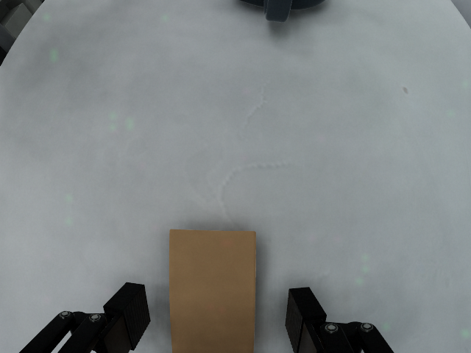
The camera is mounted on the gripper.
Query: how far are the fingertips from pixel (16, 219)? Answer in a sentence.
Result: I'd put it at 138 millimetres.
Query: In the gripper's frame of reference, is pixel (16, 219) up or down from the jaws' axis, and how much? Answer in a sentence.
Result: Shift 22 millimetres up.
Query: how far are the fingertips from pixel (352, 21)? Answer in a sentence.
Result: I'd put it at 204 millimetres.
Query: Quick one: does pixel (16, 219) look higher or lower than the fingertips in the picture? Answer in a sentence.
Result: Pixel (16, 219) is higher in the picture.
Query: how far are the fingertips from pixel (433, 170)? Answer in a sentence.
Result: I'd put it at 144 millimetres.
